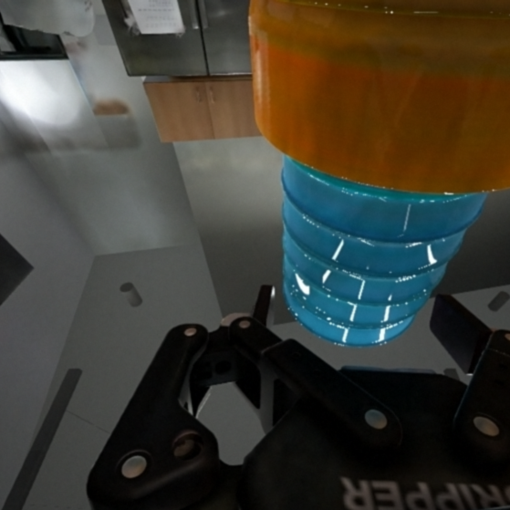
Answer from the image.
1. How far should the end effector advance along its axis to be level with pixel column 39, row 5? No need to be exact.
23 centimeters.
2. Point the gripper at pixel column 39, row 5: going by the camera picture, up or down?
Up.
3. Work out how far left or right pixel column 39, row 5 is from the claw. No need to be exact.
31 centimeters to the left.
